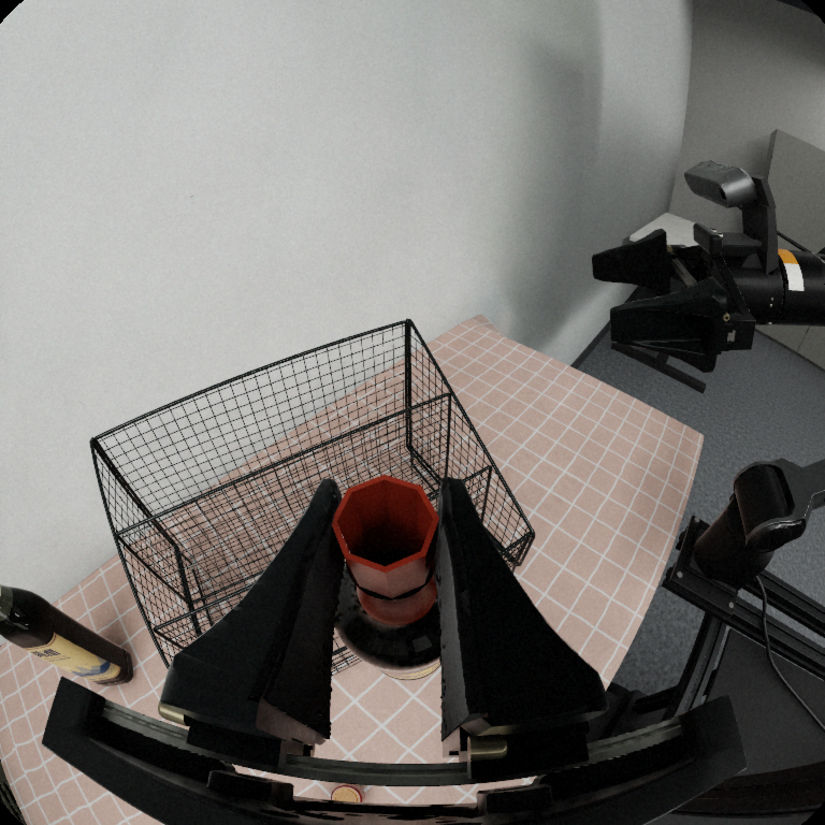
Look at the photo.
**Question:** Identify whether the black wire rack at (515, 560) is left or right of the gripper in the image. Tell me briefly.
**Answer:** The black wire rack lies to the gripper's right.

